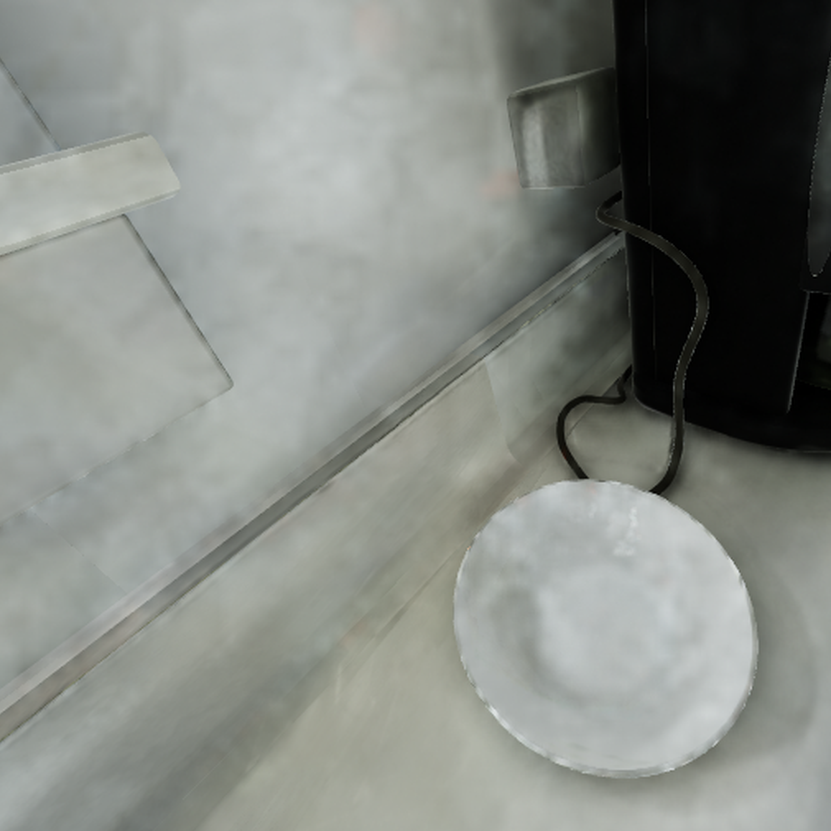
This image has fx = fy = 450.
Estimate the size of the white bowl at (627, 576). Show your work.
Real size ≈ 13.2 cm
Opposite edges: (505, 728), (705, 528)
Size in the image = √((705 − 505)² + (728 − 528)²) = 283 px
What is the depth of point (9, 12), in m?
0.135
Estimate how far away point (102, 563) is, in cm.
18.9
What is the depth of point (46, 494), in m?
0.158
